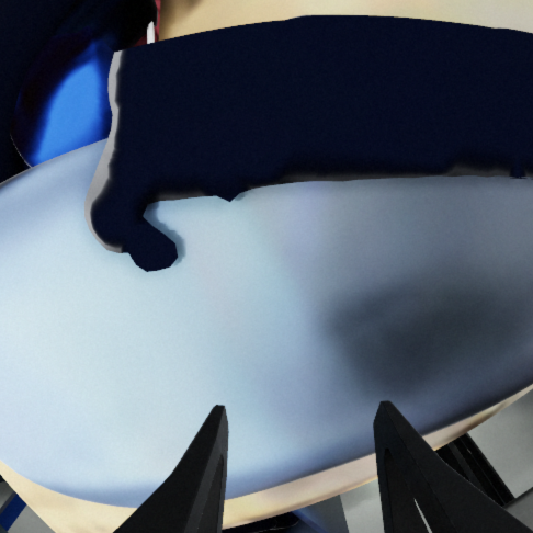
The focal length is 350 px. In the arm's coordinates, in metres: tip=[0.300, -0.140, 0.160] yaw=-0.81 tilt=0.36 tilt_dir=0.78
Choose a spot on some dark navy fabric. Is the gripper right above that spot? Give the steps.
Dark navy fabric: at (350, 126)
Spot straight below the gripper: (294, 330)
Gap right in the picture ~ 0.025 m
Gap up in the picture ~ 0.102 m
Picture right, in the arm's axes = (cos(yaw), sin(yaw)) = (cos(-0.81), sin(-0.81)) = (0.689, -0.724)
Picture up, in the arm's axes = (-sin(yaw), cos(yaw)) = (0.724, 0.689)
Move = gap right * picture right + gap up * picture up = 0.025 * (0.689, -0.724) + 0.102 * (0.724, 0.689) = (0.091, 0.052) m
New position = tip + move = (0.300, -0.140) + (0.091, 0.052) = (0.391, -0.088) m
Distance to move = sqrt(0.091**2 + 0.052**2) = 0.105 m
Lined up (within 0.02 m)? 0.105 >= 0.02, so no
